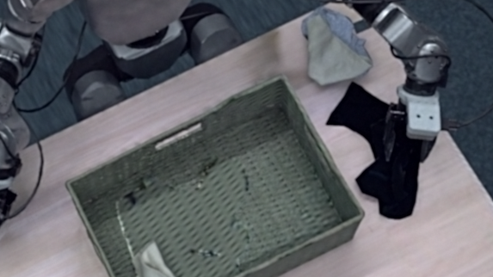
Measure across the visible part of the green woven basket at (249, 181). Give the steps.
Actual size ~ 40.0 cm
Opposite edges: (103, 265), (328, 149)
Size in pixels = sqrt((328 - 103)**2 + (265 - 149)**2) = 253 px
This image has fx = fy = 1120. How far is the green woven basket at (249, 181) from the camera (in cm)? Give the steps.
Distance = focal length * actual size / size in pixels = 1120 * 40.0 / 253 = 177.1 cm
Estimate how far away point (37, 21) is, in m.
1.64
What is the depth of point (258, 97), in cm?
177.4
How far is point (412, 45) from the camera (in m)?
1.66
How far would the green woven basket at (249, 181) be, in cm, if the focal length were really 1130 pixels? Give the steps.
Distance = focal length * actual size / size in pixels = 1130 * 40.0 / 253 = 178.7 cm
